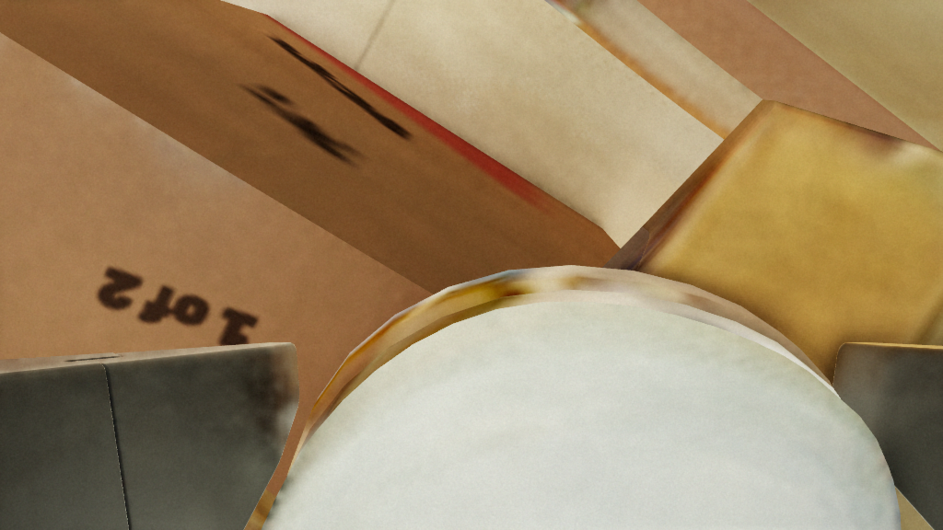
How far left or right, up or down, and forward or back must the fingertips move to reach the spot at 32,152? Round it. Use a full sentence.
The spot at 32,152 is 13 centimetres left, 2 centimetres up and 9 centimetres forward.
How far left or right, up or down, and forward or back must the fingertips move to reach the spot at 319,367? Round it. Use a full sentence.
The spot at 319,367 is 6 centimetres left, 4 centimetres down and 9 centimetres forward.
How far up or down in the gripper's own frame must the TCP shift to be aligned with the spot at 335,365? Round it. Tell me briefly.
You'd move 4 centimetres down.
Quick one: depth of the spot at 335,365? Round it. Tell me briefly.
Roughly 22 centimetres from the viewpoint.
